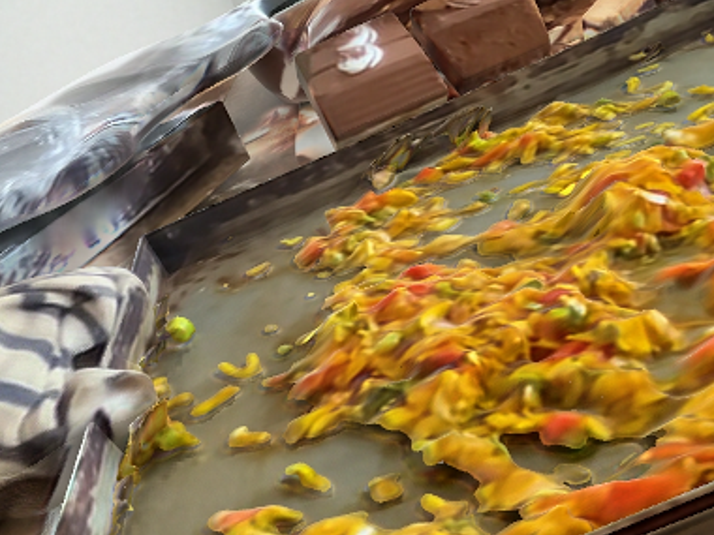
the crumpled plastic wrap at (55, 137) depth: 72.7 centimetres.
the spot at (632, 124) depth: 56.0 centimetres.
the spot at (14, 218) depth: 65.0 centimetres.
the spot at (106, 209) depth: 71.8 centimetres.
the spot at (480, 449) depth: 32.9 centimetres.
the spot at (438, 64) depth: 68.5 centimetres.
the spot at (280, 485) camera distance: 37.5 centimetres.
